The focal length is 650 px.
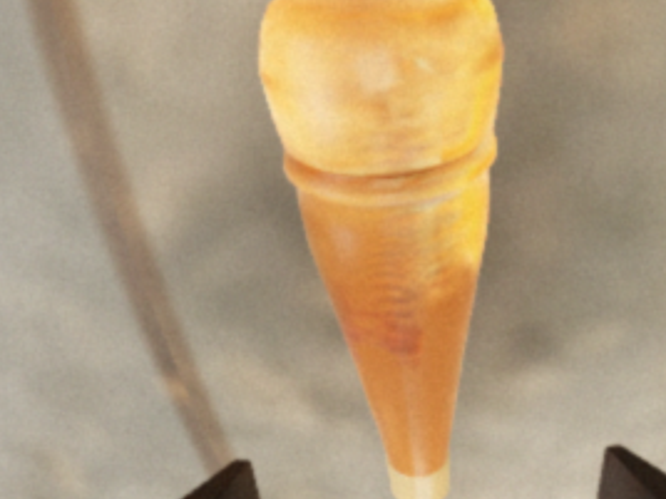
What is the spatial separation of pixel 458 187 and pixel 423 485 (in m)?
0.088

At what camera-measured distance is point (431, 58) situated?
3.22 inches

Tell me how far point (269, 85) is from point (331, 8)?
1.5 cm

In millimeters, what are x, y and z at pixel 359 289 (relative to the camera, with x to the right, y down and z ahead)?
(4, 7, 108)

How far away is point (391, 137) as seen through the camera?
0.087 metres

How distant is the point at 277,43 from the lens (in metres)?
0.088

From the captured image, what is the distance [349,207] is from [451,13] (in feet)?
0.107

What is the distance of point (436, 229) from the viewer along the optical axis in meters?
0.099

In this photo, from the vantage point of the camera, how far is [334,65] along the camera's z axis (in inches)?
3.26

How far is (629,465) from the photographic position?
0.091 metres

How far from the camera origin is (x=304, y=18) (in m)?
0.084

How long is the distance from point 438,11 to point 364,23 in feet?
0.033

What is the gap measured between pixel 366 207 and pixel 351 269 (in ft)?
0.043

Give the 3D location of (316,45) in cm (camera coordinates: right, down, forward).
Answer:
(-0.2, -2.7, 8.3)

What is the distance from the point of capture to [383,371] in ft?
0.403

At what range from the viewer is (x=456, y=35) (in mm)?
82

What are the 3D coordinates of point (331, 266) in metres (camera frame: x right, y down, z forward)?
(0.000, 0.003, 0.109)
